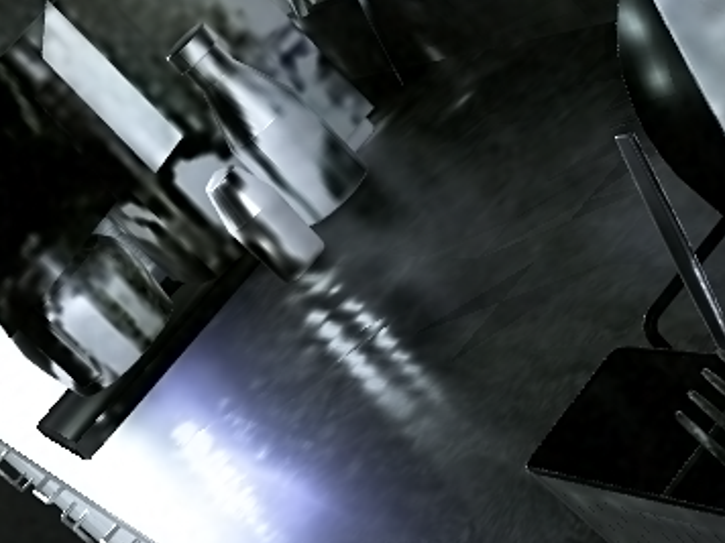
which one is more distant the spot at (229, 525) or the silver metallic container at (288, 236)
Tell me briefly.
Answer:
Farther: the silver metallic container at (288, 236)
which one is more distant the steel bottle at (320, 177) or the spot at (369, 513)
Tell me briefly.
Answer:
Farther: the steel bottle at (320, 177)
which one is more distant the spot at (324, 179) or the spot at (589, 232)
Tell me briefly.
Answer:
Farther: the spot at (324, 179)
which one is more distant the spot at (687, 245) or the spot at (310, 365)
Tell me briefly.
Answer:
Farther: the spot at (310, 365)
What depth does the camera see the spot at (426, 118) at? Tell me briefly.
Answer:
Roughly 1.71 m.
